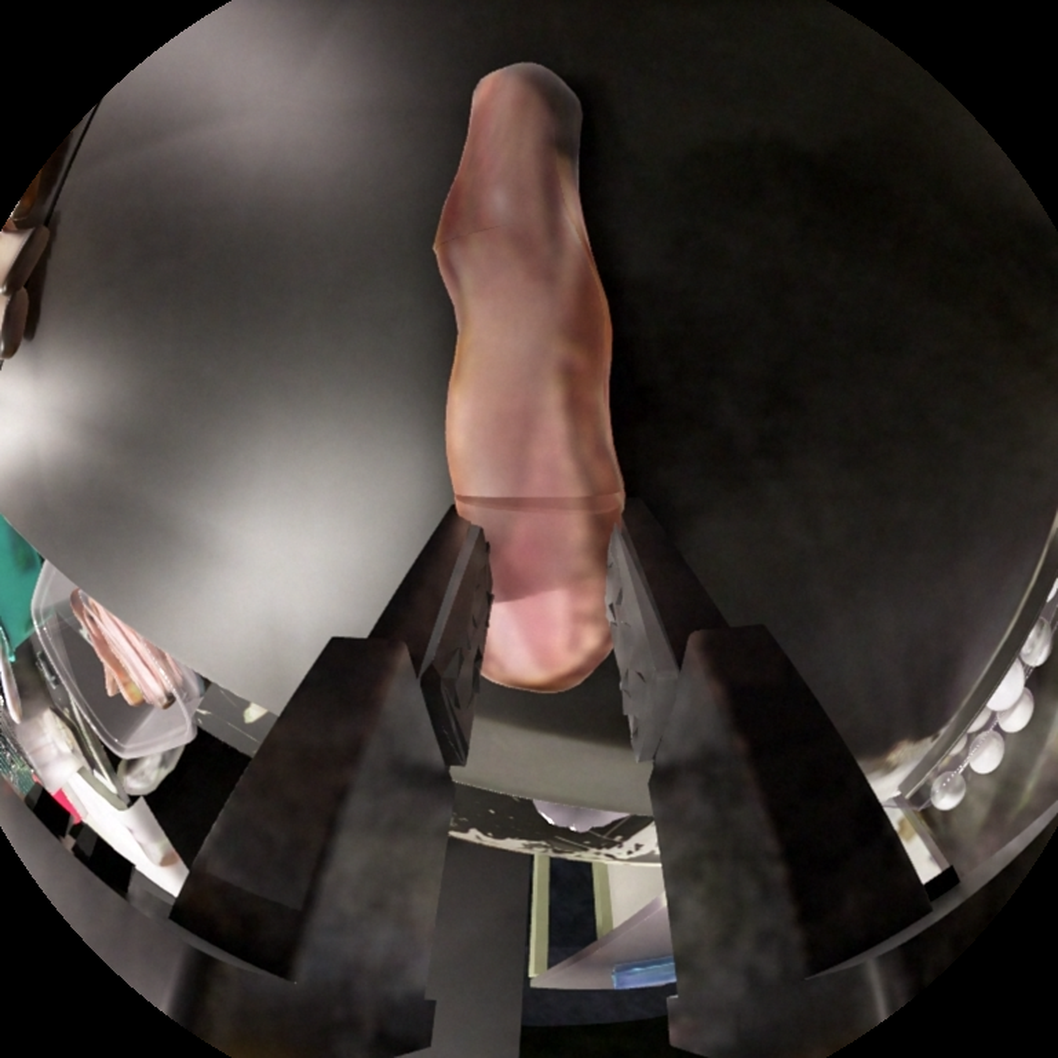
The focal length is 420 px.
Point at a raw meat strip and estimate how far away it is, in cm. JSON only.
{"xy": [536, 397], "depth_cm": 5.4}
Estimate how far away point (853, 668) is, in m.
0.10
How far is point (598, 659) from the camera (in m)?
0.08
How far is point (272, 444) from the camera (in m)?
0.09
